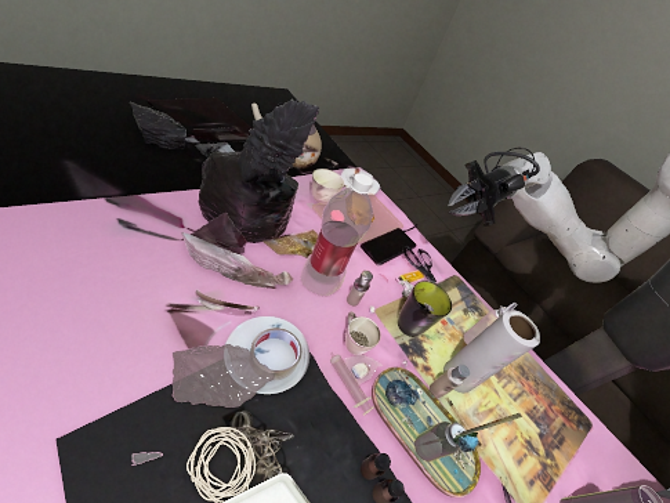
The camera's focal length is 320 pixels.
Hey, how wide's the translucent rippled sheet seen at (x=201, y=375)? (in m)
0.091
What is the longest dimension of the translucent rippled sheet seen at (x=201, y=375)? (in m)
0.152
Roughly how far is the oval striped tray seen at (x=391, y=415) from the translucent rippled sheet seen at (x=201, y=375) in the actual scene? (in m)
0.325
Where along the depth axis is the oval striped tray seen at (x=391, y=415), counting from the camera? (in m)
0.568
